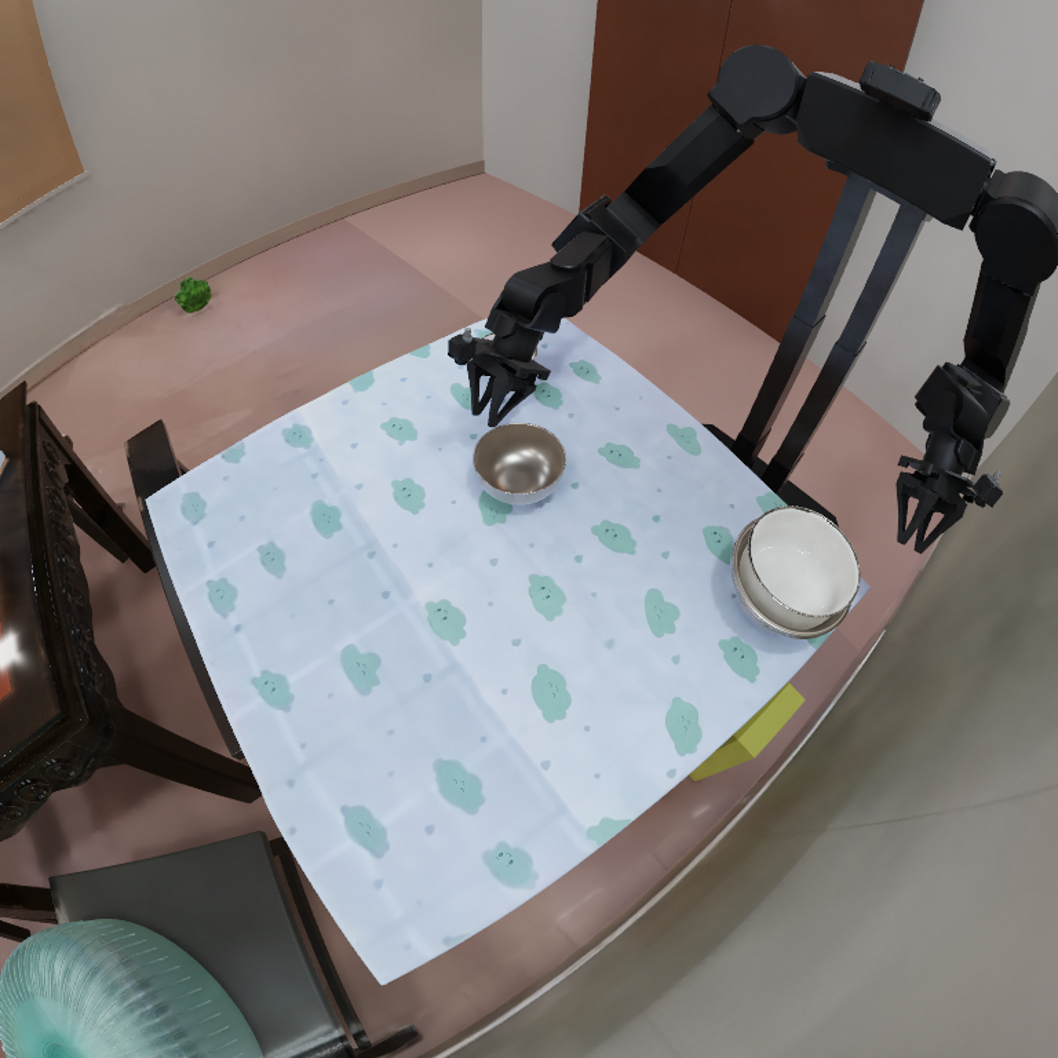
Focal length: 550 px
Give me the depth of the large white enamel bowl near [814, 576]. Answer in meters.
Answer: 0.689
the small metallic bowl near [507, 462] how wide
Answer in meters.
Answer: 0.130
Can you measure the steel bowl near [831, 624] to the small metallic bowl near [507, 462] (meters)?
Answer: 0.507
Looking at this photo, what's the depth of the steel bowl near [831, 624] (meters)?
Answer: 0.613
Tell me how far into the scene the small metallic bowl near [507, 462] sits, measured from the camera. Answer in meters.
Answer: 0.809
